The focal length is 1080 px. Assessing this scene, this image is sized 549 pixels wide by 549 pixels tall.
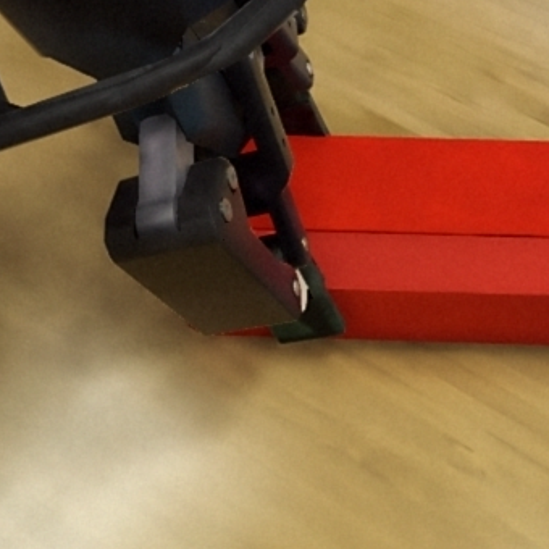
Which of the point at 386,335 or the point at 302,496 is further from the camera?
the point at 386,335

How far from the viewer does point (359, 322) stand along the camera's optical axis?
326 mm

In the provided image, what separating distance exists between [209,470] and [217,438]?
0.035 ft

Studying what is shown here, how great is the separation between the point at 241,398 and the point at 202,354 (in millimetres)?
19

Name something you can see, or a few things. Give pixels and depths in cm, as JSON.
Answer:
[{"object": "red block", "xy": [436, 225], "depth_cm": 32.4}]

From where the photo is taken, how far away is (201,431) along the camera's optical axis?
0.317 meters

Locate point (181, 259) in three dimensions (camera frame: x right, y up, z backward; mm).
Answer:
(-20, 3, -236)

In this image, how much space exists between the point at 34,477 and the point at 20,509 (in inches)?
0.41

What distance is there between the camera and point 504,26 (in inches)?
16.60

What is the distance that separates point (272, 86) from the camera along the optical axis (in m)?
0.328

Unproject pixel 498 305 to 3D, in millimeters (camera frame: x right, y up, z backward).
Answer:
(65, -9, -318)

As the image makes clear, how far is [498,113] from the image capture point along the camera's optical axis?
1.296 feet

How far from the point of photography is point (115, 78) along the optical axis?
0.532ft

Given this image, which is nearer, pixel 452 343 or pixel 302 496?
pixel 302 496

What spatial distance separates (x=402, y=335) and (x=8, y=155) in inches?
6.01

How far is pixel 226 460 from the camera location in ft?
1.023

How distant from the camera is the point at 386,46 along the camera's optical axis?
414mm
